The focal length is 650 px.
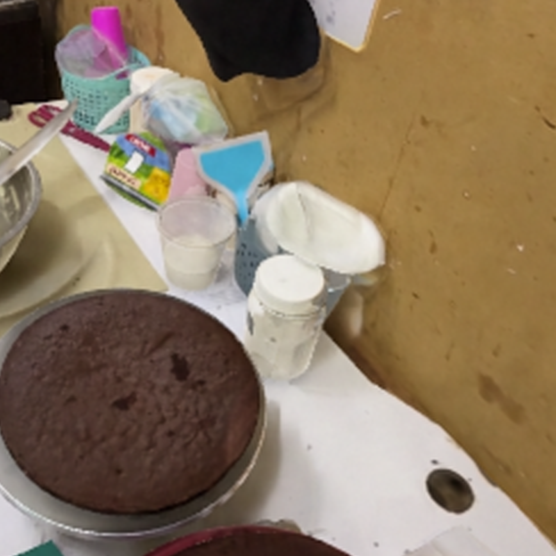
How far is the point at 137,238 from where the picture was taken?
1031mm

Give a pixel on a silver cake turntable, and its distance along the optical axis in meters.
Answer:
[71, 525], 0.567 meters

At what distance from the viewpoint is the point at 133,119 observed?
45.39 inches

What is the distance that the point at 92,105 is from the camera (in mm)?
1186

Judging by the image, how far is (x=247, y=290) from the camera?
974mm

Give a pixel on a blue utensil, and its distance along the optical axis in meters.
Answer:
[224,160], 0.944 meters

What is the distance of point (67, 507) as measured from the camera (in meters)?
0.577

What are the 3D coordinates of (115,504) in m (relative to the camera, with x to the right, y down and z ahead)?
(-0.146, 0.198, 0.575)

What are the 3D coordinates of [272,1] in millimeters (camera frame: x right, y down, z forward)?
(-9, -351, 803)

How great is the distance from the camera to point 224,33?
0.840 metres

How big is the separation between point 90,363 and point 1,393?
3.72 inches

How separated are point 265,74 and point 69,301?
390mm

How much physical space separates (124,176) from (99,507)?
63.9 cm

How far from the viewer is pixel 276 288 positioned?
2.593ft

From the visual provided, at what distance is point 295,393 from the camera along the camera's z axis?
0.873 m

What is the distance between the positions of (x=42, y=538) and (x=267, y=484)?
0.254 meters
